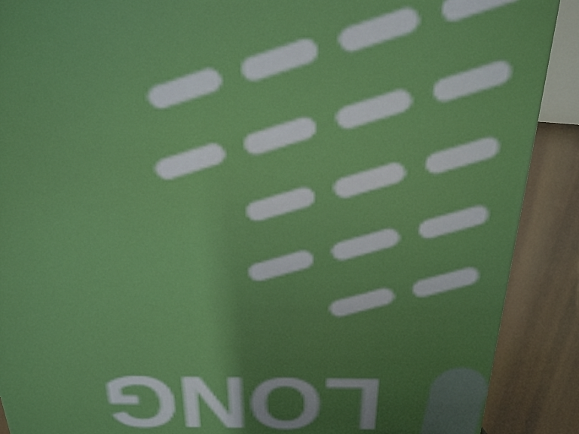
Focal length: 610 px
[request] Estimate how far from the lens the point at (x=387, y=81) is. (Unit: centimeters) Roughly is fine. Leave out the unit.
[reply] 7
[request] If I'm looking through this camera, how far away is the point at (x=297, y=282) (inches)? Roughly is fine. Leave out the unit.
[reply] 3
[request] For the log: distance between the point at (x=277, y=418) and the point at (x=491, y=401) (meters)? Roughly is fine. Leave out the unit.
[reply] 0.17
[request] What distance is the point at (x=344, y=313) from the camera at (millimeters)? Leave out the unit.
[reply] 84
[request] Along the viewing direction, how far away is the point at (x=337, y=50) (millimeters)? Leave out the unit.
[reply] 69
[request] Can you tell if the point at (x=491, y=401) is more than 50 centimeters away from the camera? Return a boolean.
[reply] false
